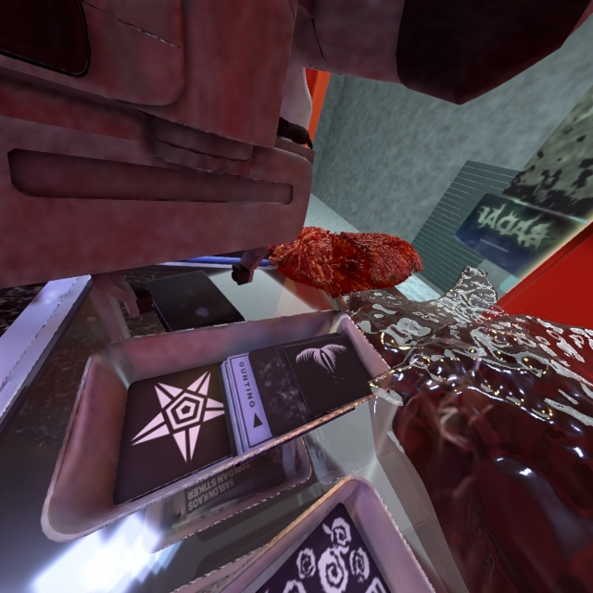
The z-distance from the camera to the spot at pixel (198, 354) is 0.15 meters.
The photo places the black sticker cards located at (260, 383) at a depth of 0.14 meters.
Depth comparison of the black star sticker card located at (160, 415) and the fern sticker located at (330, 361): the farther is the fern sticker.
From the camera's viewpoint, the closer of the spot at pixel (223, 199) and the spot at pixel (149, 142) is the spot at pixel (149, 142).
The distance between the lens and the spot at pixel (302, 182) is 0.16 meters.
Relative to the camera, the spot at pixel (565, 174) is deeper than the spot at pixel (307, 170) by 0.23 meters.
